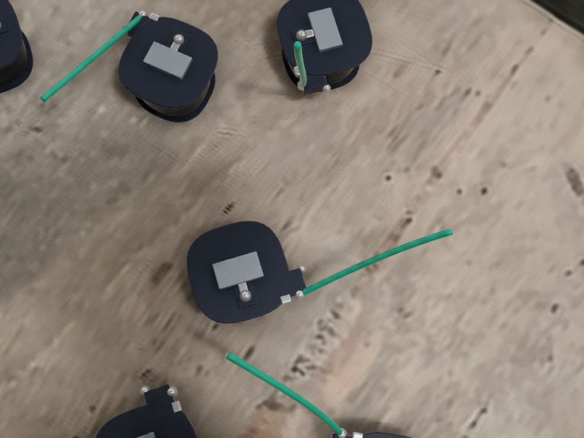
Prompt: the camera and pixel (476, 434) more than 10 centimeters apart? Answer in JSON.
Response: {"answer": true}

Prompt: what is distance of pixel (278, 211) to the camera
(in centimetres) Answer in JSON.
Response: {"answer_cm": 27.8}

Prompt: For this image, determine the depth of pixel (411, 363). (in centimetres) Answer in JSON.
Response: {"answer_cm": 26.6}

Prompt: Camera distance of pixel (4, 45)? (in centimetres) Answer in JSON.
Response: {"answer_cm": 26.7}

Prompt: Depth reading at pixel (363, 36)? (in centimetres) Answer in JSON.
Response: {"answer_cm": 27.3}

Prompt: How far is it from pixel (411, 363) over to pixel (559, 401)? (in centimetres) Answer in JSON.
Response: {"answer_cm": 5.5}

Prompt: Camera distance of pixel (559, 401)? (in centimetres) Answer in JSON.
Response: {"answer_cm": 26.5}

